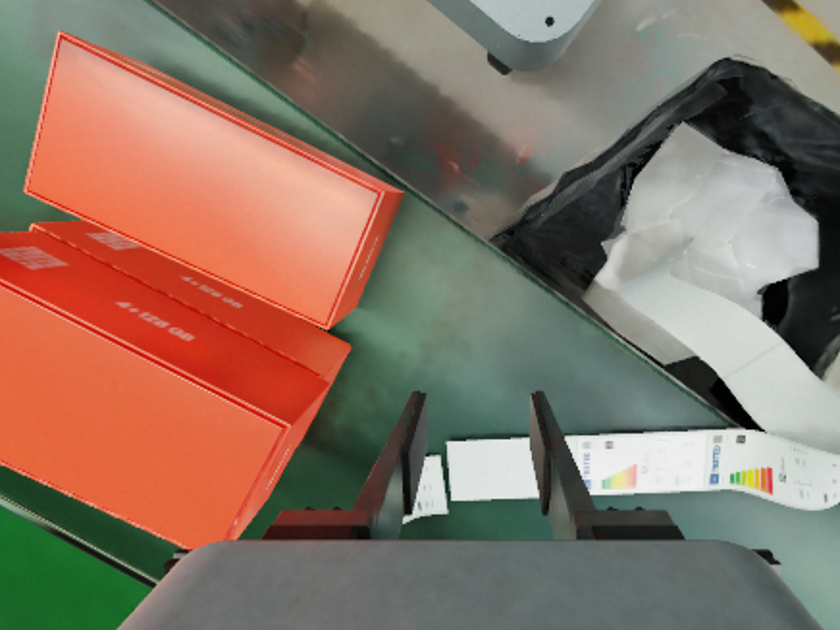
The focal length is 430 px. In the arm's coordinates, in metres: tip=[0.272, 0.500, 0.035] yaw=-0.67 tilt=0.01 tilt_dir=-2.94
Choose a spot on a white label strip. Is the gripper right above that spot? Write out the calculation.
White label strip: pixel (804, 471)
Spot straight below the gripper: (481, 348)
Error right in the image ≈ 0.224 m
Error up in the image ≈ -0.078 m
Image right, in the arm's axes = (cos(yaw), sin(yaw)) = (cos(-0.67), sin(-0.67)) = (0.784, -0.621)
Image up, in the arm's axes = (-sin(yaw), cos(yaw)) = (0.621, 0.784)
Move = error right × image right + error up × image up = 0.224 × (0.784, -0.621) + (-0.078) × (0.621, 0.784) = (0.127, -0.200) m
Target = tip + move = (0.272, 0.500) + (0.127, -0.200) = (0.399, 0.300) m
Distance to move = √(0.127² + (-0.200)²) = 0.237 m
Lined up (within 0.02 m)? 0.237 ≥ 0.02, so no
